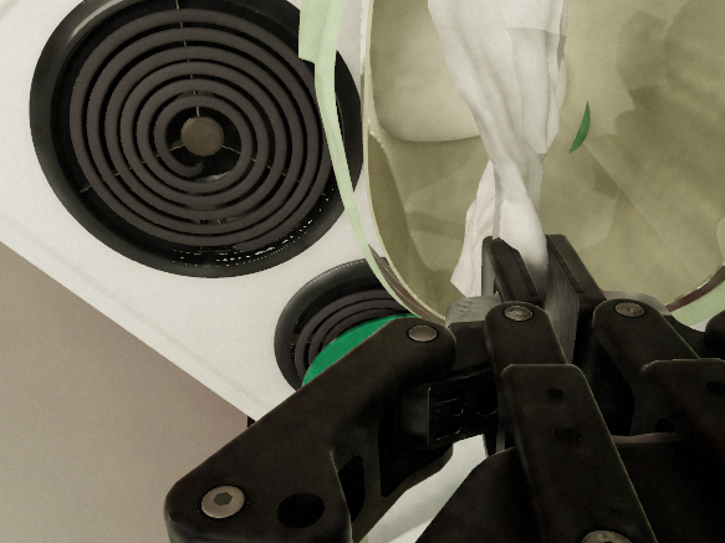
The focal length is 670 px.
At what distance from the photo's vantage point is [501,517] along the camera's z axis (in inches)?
3.25

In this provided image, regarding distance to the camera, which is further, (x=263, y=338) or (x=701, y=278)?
(x=263, y=338)

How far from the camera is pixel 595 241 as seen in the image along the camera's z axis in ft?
1.336

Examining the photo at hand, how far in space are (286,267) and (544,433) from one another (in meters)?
0.504

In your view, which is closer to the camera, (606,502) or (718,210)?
(606,502)

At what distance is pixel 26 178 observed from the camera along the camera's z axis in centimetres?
51.1

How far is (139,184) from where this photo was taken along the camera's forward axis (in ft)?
1.690

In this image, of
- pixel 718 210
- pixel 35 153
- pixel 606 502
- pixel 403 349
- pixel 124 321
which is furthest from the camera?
pixel 124 321

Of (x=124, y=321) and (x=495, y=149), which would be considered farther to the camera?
(x=124, y=321)

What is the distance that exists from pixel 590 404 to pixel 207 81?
439 mm

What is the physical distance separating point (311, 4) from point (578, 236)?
0.213 metres

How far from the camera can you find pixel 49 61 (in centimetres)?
46.0

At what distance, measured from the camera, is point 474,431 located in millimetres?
123

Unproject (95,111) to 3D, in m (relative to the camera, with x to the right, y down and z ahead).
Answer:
(-0.192, -0.115, 0.478)

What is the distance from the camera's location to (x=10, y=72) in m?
0.466

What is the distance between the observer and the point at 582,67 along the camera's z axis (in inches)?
17.51

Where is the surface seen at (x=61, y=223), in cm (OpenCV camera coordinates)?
(-24.1, -3.9, 53.5)

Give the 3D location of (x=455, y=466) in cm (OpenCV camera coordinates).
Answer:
(9.9, 20.7, 70.6)

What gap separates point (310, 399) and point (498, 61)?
0.379 feet

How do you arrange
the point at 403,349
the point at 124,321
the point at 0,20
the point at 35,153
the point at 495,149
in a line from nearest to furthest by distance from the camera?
the point at 403,349, the point at 495,149, the point at 0,20, the point at 35,153, the point at 124,321

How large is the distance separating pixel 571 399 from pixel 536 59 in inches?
4.82

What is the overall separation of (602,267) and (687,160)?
75 mm

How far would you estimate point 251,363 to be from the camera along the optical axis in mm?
639
